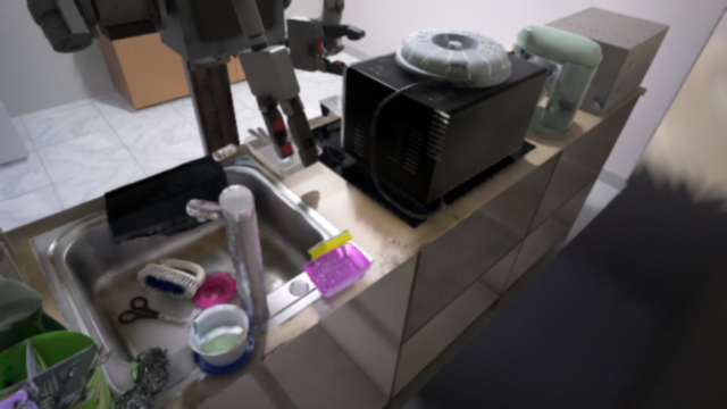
Question: Tell me how far into the scene the black cloth near [189, 178] sits, measured from the camera.
Answer: 110.4 centimetres.

Question: Which is farther from the spot the photo was taken from, the pink sponge holder near [333, 264] or the chrome tap near [248, 288]?
Answer: The pink sponge holder.

Question: Which is further off, the grey lid near [466, 67] or the steel wool scrubber near [147, 369]?
Answer: The grey lid.

